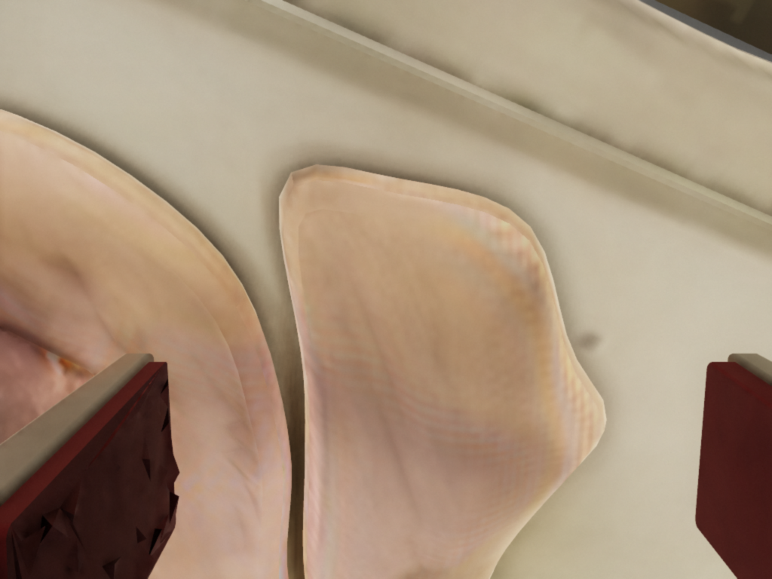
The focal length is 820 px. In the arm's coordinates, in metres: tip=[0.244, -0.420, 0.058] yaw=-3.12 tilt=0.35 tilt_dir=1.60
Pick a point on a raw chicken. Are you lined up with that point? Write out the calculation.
Raw chicken: pixel (415, 391)
Going straight down, the gripper lands at: (429, 313)
Offset right in the image ≈ -0.002 m
Offset up in the image ≈ -0.013 m
Image right, in the arm's axes = (cos(yaw), sin(yaw)) = (cos(-3.12), sin(-3.12)) = (-1.000, -0.022)
Image up, in the arm's axes = (-sin(yaw), cos(yaw)) = (0.022, -1.000)
Move = offset right * image right + offset up * image up = -0.002 * (-1.000, -0.022) + (-0.013) * (0.022, -1.000) = (0.002, 0.013) m
Goal = tip + move = (0.244, -0.420) + (0.002, 0.013) = (0.246, -0.407) m
Length of the move = sqrt(0.002^2 + 0.013^2) = 0.013 m
Lined up (within 0.02 m)? 0.013 < 0.02, so yes
